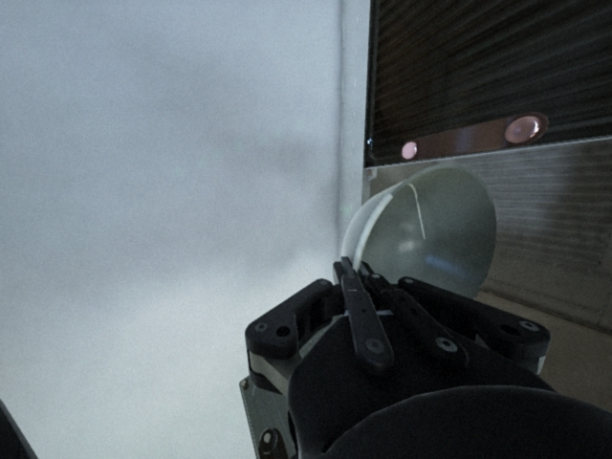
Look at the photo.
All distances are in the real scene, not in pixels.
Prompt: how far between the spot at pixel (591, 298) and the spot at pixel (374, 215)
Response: 40.0 cm or so.

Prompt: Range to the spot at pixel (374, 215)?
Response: 13.2 cm or so.

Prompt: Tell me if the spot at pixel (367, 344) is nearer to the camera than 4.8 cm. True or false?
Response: false

